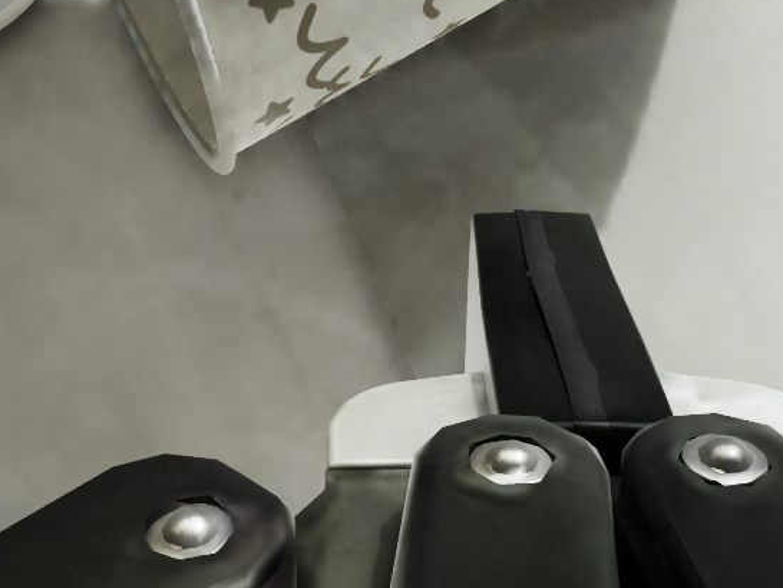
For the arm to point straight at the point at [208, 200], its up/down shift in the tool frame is 0.032 meters down.
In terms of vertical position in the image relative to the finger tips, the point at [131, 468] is further down.
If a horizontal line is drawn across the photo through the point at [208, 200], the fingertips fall below it.
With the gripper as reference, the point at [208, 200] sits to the left.
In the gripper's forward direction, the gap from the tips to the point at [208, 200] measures 0.101 meters.
